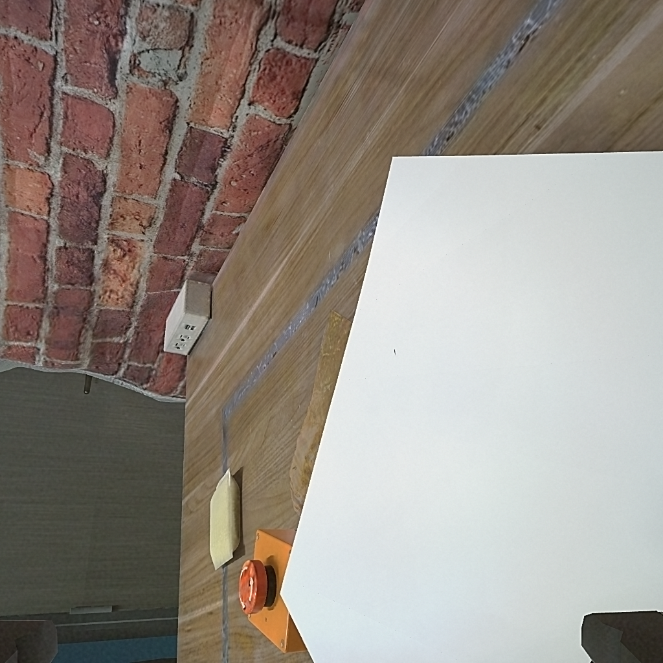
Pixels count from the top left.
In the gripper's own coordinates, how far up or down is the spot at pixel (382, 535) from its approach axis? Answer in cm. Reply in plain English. In the gripper's frame, the vertical correction needed to align with the spot at pixel (382, 535) is 5.0cm down.
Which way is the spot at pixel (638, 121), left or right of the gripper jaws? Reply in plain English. To bring the tool in line with the spot at pixel (638, 121), nudge it right.
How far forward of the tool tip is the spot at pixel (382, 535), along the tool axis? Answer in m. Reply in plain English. The approach-axis offset between the TCP and the spot at pixel (382, 535) is 0.192m.
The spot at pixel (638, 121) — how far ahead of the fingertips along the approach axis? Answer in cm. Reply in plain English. Ignoring sideways offset, the spot at pixel (638, 121) is ahead of the fingertips along the gripper's pointing direction by 19.6cm.
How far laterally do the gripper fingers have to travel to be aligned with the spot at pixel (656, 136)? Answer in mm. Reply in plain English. With respect to the gripper tips, the lateral displacement of the spot at pixel (656, 136) is 161mm to the right.
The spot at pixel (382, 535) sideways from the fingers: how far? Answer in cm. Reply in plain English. In the left-right direction, the spot at pixel (382, 535) is displaced from the claw by 3.0cm to the right.
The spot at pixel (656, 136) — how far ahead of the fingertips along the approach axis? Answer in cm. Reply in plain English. For the fingertips to be even with the spot at pixel (656, 136), the arm must advance 18.6cm.
